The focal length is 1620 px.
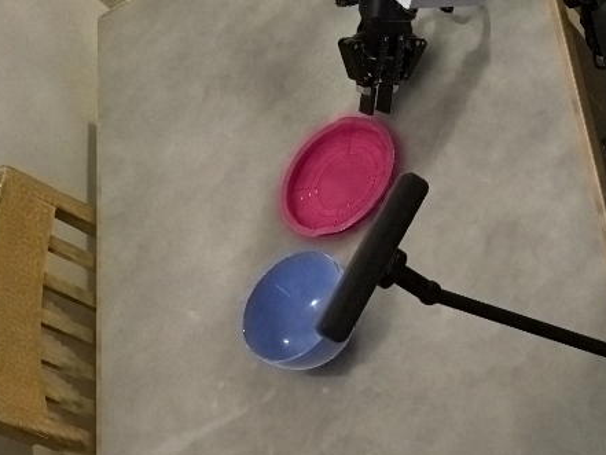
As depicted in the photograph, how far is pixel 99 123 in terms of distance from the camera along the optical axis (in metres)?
2.48

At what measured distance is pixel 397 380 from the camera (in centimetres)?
189.9

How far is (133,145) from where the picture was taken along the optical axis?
2.41 meters

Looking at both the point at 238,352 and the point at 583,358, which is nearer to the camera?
the point at 583,358

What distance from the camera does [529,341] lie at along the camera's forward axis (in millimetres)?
1813

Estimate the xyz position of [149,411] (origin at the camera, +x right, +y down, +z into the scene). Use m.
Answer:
(-0.200, 0.240, 2.119)

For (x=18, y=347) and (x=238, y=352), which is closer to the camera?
(x=238, y=352)

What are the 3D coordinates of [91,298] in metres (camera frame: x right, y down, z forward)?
(-0.307, 0.104, 2.364)

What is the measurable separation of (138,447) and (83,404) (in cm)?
16.9

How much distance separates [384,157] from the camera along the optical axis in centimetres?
208.5

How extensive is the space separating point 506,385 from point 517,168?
0.29 m

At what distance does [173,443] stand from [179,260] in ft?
0.92

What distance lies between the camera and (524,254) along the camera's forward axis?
187.7 centimetres

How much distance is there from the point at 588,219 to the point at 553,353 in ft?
0.55

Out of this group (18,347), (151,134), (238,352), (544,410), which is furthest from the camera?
(151,134)

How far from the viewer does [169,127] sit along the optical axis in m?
2.38

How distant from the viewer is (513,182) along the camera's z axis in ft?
6.36
